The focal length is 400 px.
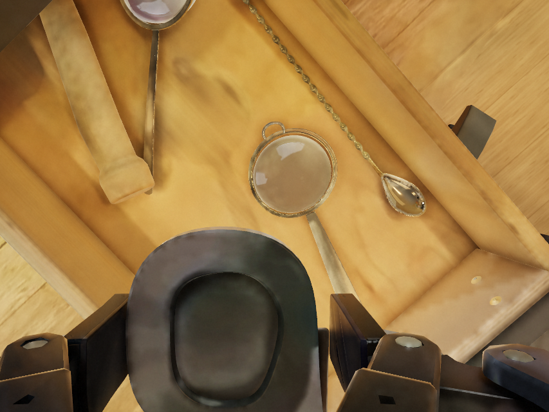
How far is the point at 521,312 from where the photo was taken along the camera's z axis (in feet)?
0.918

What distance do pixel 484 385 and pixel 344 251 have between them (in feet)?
0.919

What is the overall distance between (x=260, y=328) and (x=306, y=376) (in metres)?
0.018

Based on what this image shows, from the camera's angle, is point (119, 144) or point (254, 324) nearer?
point (254, 324)

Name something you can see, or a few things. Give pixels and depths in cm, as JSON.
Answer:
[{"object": "long utensil", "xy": [416, 206], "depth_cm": 34.9}, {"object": "wooden utensil", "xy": [64, 27], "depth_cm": 29.6}, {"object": "small strainer", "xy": [294, 160], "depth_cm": 32.1}]

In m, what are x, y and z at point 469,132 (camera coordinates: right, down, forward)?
(0.385, -0.146, 0.806)

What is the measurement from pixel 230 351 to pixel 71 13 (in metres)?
0.300

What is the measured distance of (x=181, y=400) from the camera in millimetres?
113

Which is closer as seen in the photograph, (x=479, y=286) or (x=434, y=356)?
(x=434, y=356)

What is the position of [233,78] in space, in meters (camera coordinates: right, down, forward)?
(-0.035, -0.108, 0.335)

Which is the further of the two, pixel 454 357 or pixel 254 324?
pixel 454 357

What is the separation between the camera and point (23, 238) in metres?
0.255

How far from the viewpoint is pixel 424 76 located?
37.56 inches

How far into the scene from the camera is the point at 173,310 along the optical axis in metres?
0.112

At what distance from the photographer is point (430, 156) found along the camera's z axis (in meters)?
0.294

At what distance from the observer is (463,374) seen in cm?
8.1

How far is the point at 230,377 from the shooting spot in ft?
0.384

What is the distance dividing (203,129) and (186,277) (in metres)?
0.247
